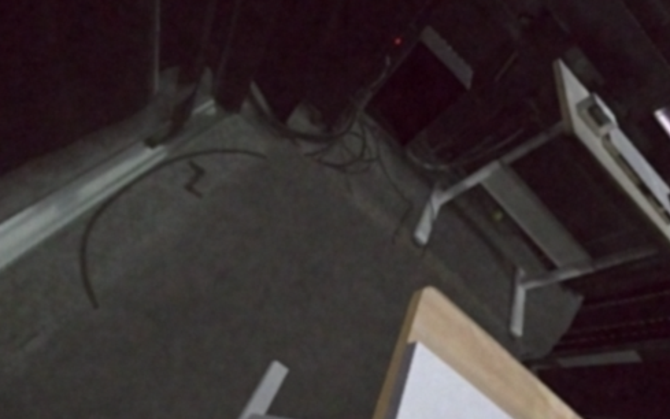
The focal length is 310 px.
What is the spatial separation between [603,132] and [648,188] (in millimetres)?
234

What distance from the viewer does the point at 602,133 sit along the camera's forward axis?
1.03m

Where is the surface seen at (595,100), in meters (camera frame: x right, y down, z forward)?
(0.783, -0.310, 1.002)

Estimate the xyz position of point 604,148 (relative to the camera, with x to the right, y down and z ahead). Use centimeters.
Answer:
(84.6, -17.4, 102.3)

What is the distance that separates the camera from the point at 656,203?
1027mm

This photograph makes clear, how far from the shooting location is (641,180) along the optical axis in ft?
3.34

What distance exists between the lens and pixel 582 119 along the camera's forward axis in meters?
1.02

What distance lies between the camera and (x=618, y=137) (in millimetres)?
1115

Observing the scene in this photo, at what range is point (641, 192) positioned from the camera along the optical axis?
40.64 inches

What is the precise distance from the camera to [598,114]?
100.3cm

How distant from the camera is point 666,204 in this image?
1060 millimetres

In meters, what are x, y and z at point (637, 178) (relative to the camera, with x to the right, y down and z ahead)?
(0.956, -0.080, 1.020)

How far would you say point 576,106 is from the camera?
3.492ft

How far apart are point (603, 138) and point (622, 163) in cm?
9.8
